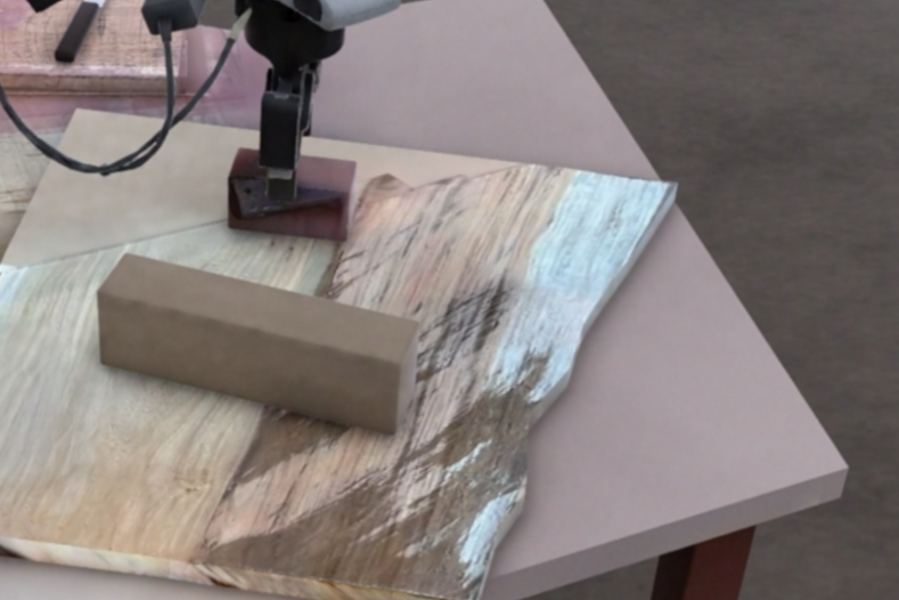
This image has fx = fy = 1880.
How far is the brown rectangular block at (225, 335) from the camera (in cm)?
130.1
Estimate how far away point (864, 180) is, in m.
3.173
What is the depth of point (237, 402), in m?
1.319
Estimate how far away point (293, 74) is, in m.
1.370
